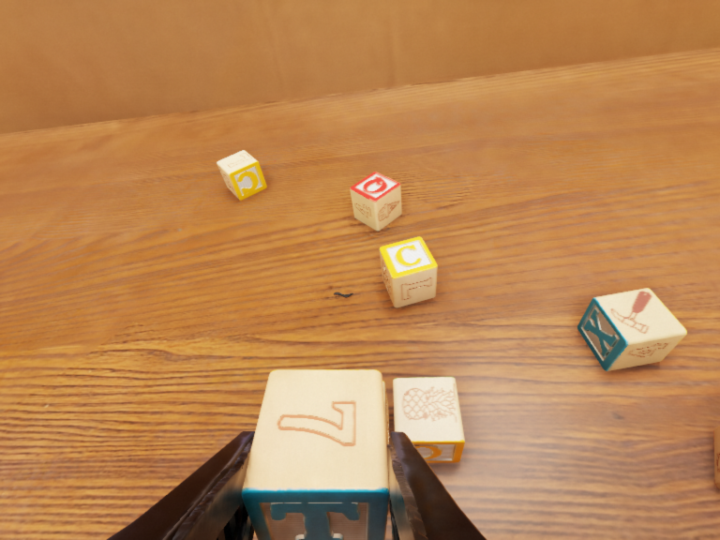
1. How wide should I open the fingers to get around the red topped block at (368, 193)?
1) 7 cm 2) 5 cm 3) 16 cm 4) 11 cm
2) 5 cm
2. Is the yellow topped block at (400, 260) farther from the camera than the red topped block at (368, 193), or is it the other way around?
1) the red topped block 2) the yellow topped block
1) the red topped block
